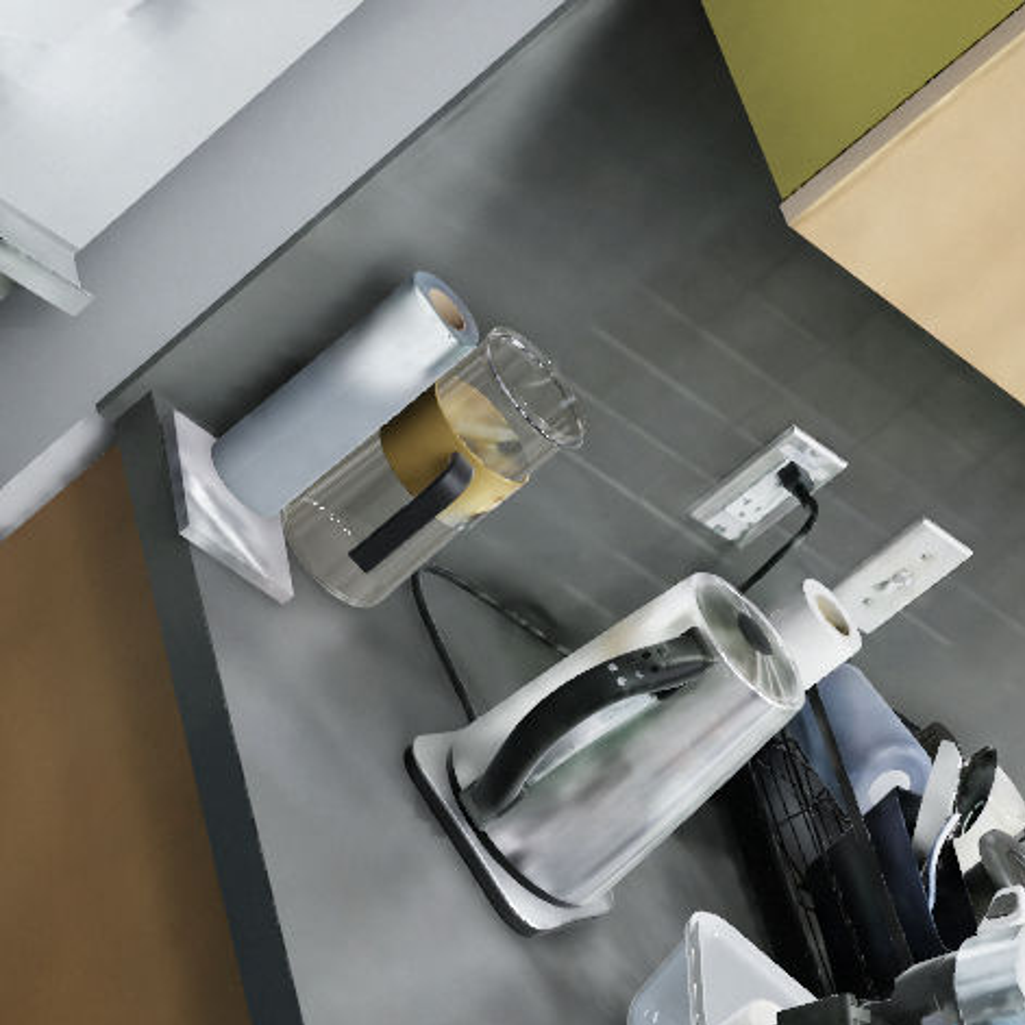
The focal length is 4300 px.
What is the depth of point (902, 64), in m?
2.69
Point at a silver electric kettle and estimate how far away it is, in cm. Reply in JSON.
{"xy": [664, 701], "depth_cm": 293.9}
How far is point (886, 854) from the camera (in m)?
3.25
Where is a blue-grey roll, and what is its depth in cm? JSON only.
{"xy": [260, 449], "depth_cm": 301.8}
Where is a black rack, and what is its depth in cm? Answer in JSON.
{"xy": [897, 943], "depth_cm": 318.8}
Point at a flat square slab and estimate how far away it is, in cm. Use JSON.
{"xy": [190, 445], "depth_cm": 302.8}
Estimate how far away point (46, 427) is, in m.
3.11
